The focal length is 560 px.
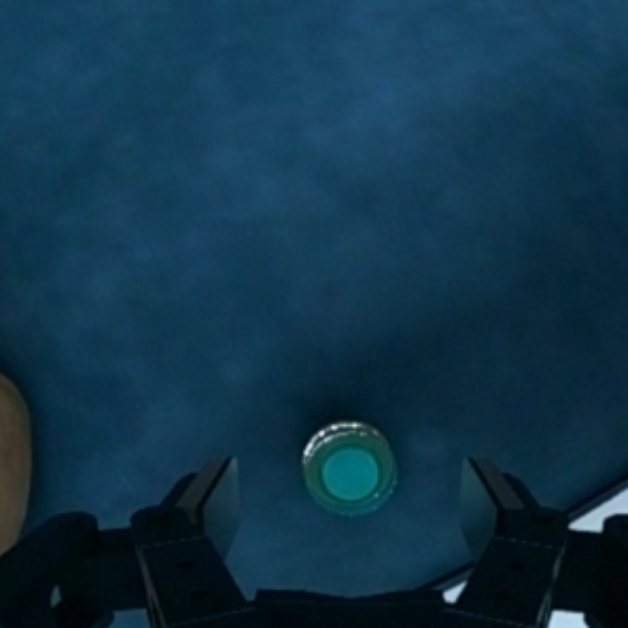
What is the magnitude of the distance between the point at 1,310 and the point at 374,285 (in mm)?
139

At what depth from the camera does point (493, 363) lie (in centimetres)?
18.1

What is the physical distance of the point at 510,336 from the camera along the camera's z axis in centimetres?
18.0

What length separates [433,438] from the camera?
0.184 meters

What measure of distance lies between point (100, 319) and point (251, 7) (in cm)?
12.2

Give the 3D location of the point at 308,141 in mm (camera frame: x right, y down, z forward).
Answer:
(-2, -57, 178)

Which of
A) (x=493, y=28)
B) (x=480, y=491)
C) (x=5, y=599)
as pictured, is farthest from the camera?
(x=493, y=28)

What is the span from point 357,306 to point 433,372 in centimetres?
3.4

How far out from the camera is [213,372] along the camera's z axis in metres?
0.187

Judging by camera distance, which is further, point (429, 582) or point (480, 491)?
point (429, 582)

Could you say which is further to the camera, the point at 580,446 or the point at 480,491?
the point at 580,446

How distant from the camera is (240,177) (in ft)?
0.592

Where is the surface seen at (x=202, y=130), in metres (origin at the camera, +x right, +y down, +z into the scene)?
(-0.038, -0.063, 0.180)

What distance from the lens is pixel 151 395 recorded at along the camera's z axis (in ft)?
0.619

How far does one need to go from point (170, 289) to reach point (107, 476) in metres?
0.075

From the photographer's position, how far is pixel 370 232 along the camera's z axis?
7.07 inches

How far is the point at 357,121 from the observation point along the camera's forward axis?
0.580 ft

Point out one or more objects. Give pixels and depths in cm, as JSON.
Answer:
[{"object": "teal disc", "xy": [344, 455], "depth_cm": 17.3}]
